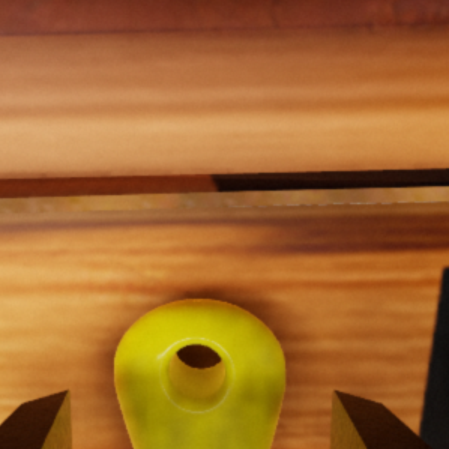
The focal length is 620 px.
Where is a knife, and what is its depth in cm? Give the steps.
Location: (219, 427)
Edge pixels: (122, 411), (280, 411)
Apparent size = 280 - 122 = 158 px
Physical size: about 2.9 cm
Distance = focal length * physical size / apparent size = 620 * 2.9 / 158 = 11.4 cm
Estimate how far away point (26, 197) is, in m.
0.098
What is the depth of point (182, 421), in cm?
11.0
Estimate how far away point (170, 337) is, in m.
0.109
